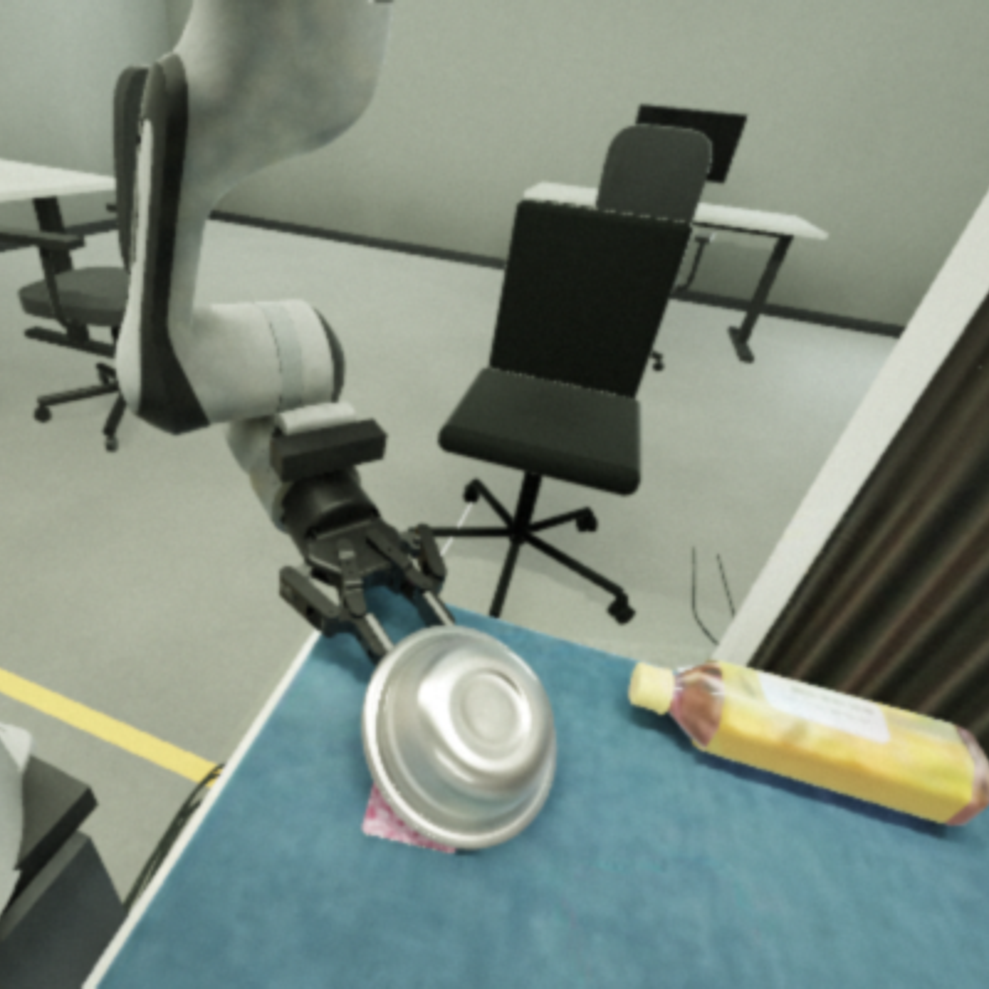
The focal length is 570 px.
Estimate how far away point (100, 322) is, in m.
1.791
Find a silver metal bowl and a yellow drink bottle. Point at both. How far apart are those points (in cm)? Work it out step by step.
Silver metal bowl: pixel (466, 718), depth ~ 33.1 cm
Yellow drink bottle: pixel (916, 745), depth ~ 35.3 cm
Gap in the image plane ~ 28.3 cm
Depth gap = 35.3 - 33.1 = 2.2 cm
Distance = sqrt(gap in the image plane**2 + depth gap**2) = sqrt(28.3**2 + 2.2**2) = 28.4 cm
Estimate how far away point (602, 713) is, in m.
0.422
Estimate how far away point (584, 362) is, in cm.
153.1
